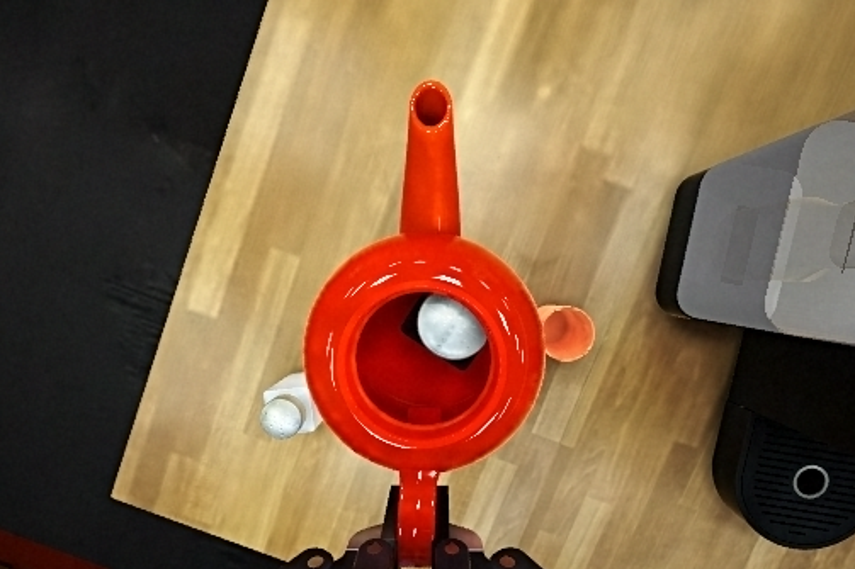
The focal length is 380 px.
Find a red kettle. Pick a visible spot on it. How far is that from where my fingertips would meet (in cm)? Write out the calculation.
Where the fingertips would meet: at (419, 506), depth ≈ 17.6 cm
Red kettle: at (432, 432), depth ≈ 14.5 cm
Ahead = object depth − fingertip depth = 14.5 − 17.6 = -3.1 cm
Right of the fingertips ≈ 0.7 cm
Down from the fingertips ≈ -4.5 cm
Total distance = √(ahead² + right² + down²) = √((-3.1)² + 0.7² + (-4.5)²) = 5.5 cm
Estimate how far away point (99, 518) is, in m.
1.14
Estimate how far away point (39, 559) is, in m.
1.15
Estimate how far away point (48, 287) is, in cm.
107.8
